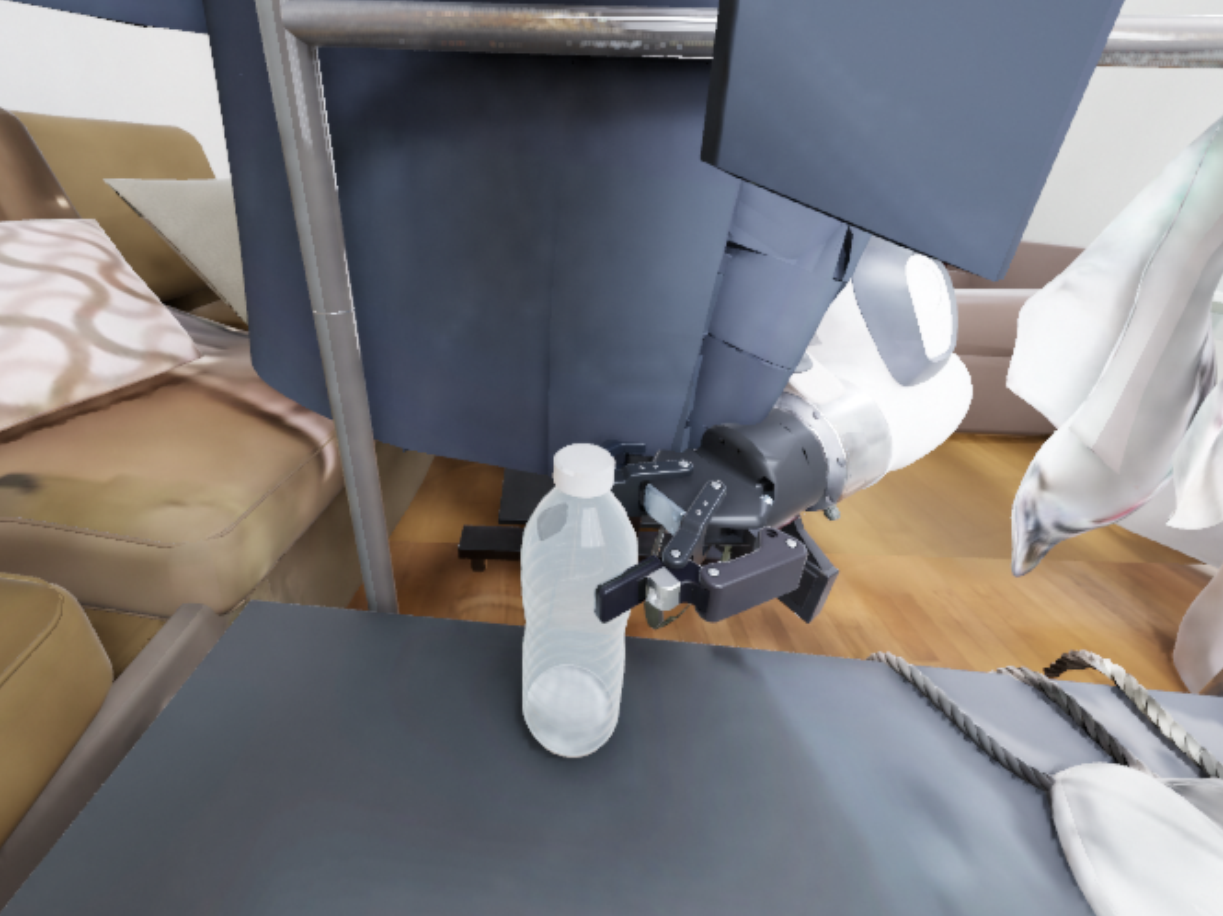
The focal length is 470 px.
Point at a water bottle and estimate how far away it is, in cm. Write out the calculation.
Position in the image: (560, 604)
Edge pixels: (525, 621), (627, 621)
Apparent span = 627 - 525 = 102 px
Physical span ≈ 5.5 cm
Distance = focal length · physical span / apparent span = 470 · 5.5 / 102 = 25.3 cm
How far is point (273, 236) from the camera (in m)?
0.366
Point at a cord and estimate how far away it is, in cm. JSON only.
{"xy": [1128, 756], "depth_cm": 30.9}
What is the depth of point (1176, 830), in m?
0.257
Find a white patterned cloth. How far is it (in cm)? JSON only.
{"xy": [1166, 407], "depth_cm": 30.5}
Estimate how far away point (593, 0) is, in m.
0.236
